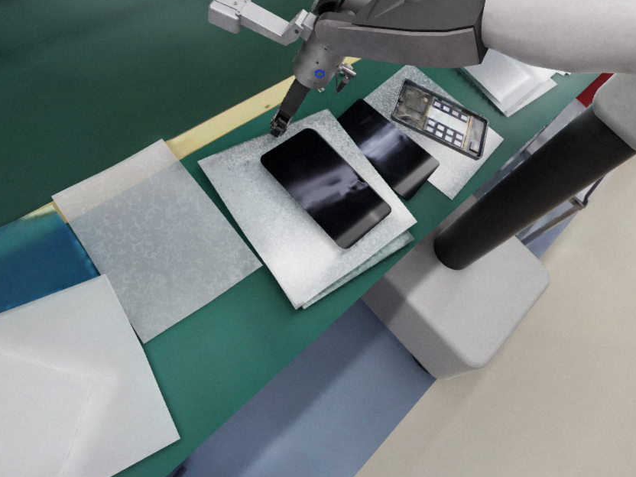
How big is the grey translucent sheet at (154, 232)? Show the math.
True size ≈ 19.2 cm
Endpoints: (97, 269), (210, 198)
Size in the image = √((210 − 97)² + (269 − 198)²) = 133 px
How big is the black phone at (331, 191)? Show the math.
True size ≈ 19.7 cm
Endpoints: (284, 141), (369, 231)
Size in the image = √((369 − 284)² + (231 − 141)²) = 124 px
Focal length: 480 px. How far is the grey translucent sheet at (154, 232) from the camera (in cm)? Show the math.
Distance from the camera = focal length × true size ÷ size in the image = 480 × 19.2 ÷ 133 = 69.3 cm
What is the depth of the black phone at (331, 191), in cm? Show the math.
Distance from the camera = focal length × true size ÷ size in the image = 480 × 19.7 ÷ 124 = 76.3 cm
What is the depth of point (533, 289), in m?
1.479
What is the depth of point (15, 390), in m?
0.560
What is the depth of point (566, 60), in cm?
42.2
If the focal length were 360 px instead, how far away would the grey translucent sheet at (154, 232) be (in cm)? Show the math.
Distance from the camera = focal length × true size ÷ size in the image = 360 × 19.2 ÷ 133 = 52.0 cm
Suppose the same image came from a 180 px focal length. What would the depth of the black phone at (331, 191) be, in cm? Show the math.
Distance from the camera = focal length × true size ÷ size in the image = 180 × 19.7 ÷ 124 = 28.6 cm
